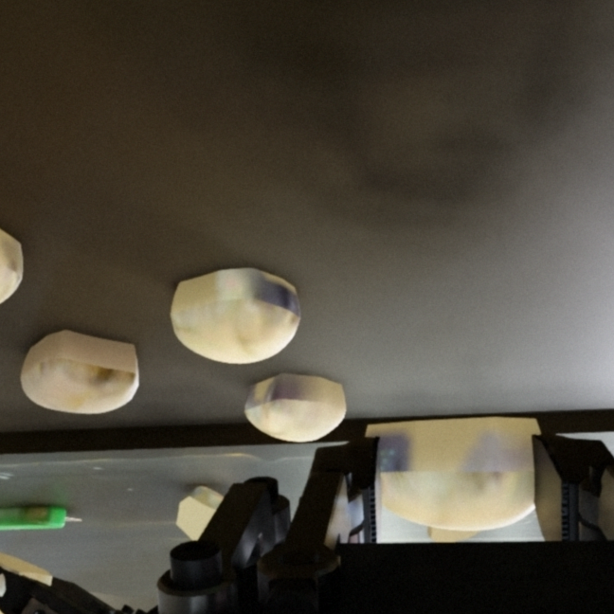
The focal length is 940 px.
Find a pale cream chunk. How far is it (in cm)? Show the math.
Location: (496, 483)
Opposite edges: (452, 418), (457, 529)
Size in pixels = √((457 - 452)² + (529 - 418)²) = 111 px
True size ≈ 2.6 cm
Depth = focal length · true size / size in pixels = 940 · 2.6 / 111 = 22.0 cm
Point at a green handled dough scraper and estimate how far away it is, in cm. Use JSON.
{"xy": [16, 516], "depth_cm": 77.0}
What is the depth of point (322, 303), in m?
0.342
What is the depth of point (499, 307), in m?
0.349
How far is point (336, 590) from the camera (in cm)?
12.2
